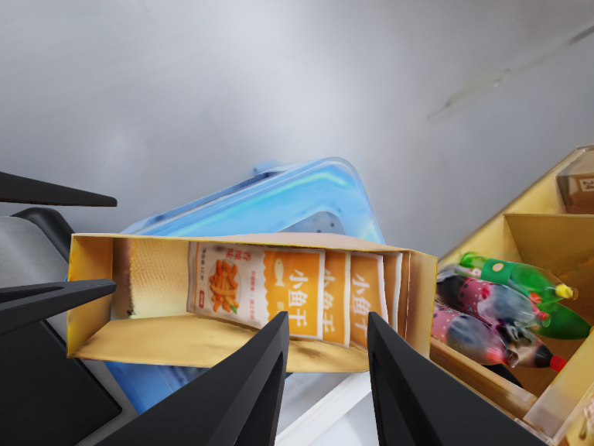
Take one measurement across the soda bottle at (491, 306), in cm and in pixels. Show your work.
Real size ≈ 10.0 cm
Endpoints: (487, 322), (497, 283)
Size in pixels = √((497 − 487)² + (322 − 283)²) = 40 px
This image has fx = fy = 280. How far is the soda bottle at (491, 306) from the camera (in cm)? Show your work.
Depth = focal length × real size / size in pixels = 280 × 10.0 / 40 = 70.0 cm
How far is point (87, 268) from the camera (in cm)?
17.7
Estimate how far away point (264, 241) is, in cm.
16.5
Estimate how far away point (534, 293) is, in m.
0.699
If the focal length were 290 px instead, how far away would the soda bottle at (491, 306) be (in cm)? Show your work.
Depth = focal length × real size / size in pixels = 290 × 10.0 / 40 = 72.5 cm
